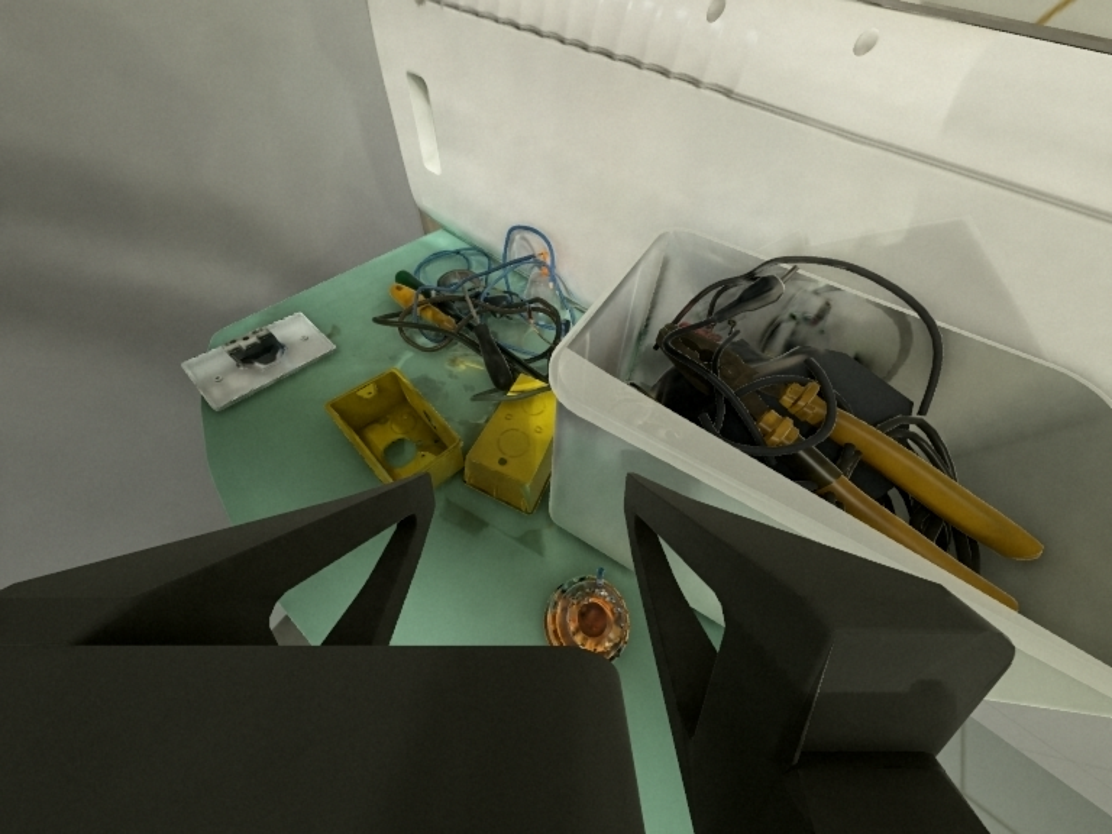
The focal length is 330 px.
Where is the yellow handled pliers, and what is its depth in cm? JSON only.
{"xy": [846, 430], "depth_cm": 18.9}
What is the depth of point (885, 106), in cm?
17.9
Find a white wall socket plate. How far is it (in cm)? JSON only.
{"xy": [248, 372], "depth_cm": 33.3}
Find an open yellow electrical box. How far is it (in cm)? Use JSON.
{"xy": [378, 422], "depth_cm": 31.7}
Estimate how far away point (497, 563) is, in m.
0.26
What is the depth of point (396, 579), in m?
0.09
